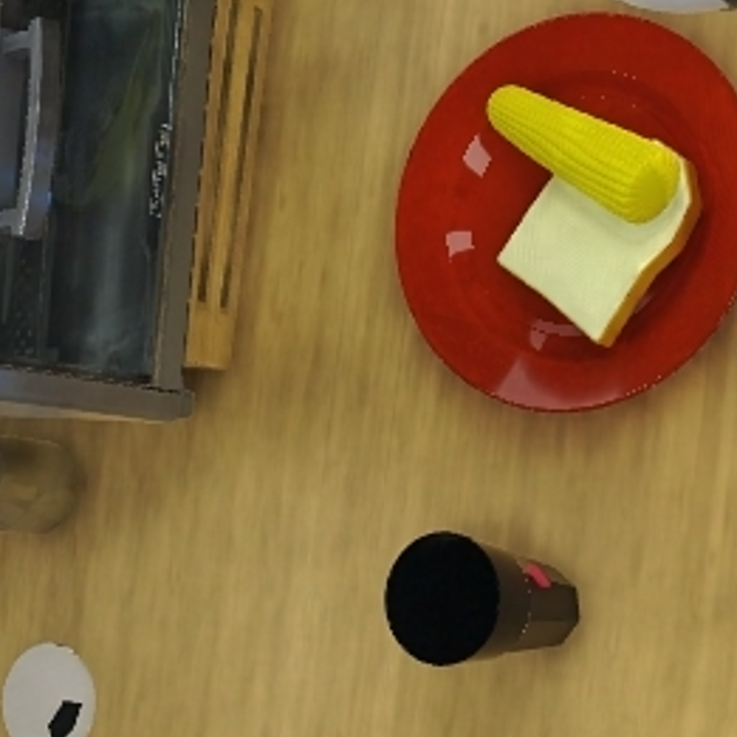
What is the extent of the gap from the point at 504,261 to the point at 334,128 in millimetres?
189

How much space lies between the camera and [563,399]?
3.959 feet

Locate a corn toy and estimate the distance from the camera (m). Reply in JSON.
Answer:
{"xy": [597, 148], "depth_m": 1.153}

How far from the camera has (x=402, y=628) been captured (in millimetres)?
1131

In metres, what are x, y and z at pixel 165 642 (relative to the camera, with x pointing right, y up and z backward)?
(-0.145, -0.195, -1.371)

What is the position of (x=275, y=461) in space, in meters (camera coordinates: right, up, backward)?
(-0.065, -0.065, -1.341)

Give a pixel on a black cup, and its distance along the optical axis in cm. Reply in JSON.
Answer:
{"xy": [450, 600], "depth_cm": 117.8}

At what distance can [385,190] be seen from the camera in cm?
132.1

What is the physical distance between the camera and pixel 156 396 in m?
1.281

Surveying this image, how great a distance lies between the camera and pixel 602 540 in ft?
3.943

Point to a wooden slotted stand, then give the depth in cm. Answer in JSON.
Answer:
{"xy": [232, 18], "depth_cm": 135.9}

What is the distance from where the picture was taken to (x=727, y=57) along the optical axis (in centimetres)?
119.9

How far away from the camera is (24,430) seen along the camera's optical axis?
1.465 metres

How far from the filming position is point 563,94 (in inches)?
49.14
